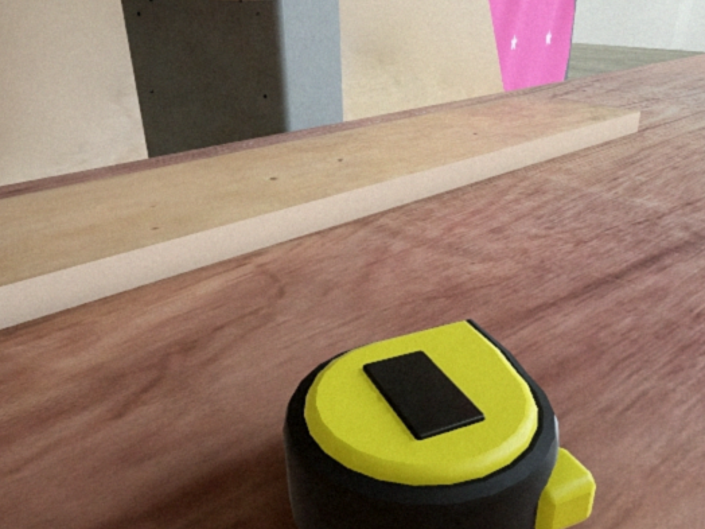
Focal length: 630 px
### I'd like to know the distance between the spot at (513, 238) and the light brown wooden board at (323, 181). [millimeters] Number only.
118

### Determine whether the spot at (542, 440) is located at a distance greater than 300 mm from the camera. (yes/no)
No

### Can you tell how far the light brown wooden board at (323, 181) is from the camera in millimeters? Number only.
382

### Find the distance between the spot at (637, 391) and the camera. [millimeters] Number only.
211

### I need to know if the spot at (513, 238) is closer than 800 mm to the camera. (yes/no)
Yes

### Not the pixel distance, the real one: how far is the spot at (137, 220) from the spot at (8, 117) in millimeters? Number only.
937

